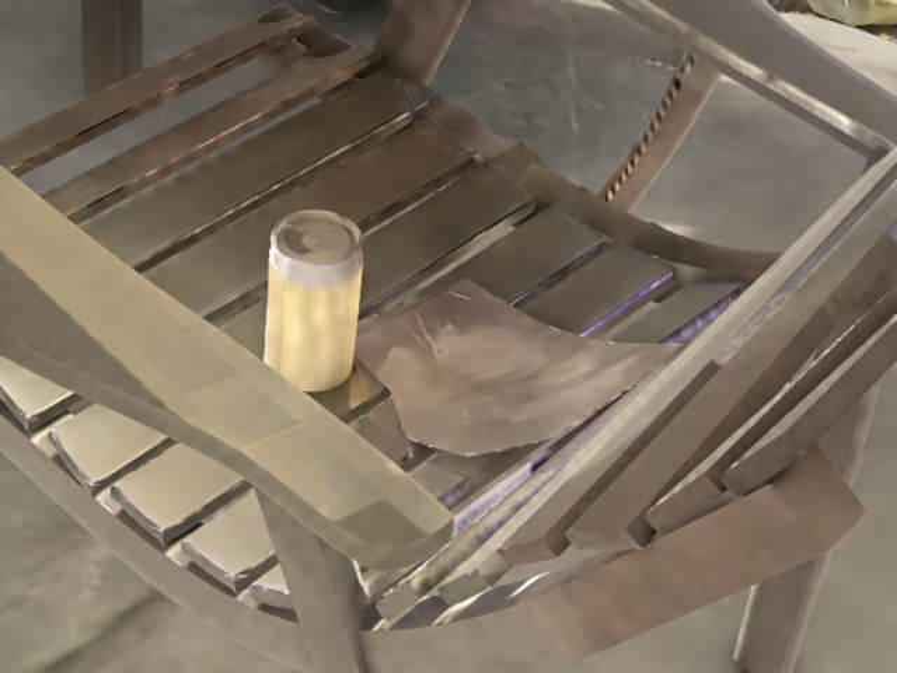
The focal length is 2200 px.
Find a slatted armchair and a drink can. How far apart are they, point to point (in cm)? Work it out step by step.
Slatted armchair: at (694, 473), depth ~ 97.5 cm
Drink can: at (320, 328), depth ~ 136.2 cm
Offset across the image ~ 19.9 cm
Depth offset = 136.2 - 97.5 = 38.7 cm
Distance = sqrt(offset across the image**2 + depth offset**2) = sqrt(19.9**2 + 38.7**2) = 43.5 cm
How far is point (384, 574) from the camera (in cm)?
118.3
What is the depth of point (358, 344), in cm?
143.0
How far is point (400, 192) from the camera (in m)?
1.553
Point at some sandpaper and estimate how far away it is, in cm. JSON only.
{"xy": [498, 383], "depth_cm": 138.7}
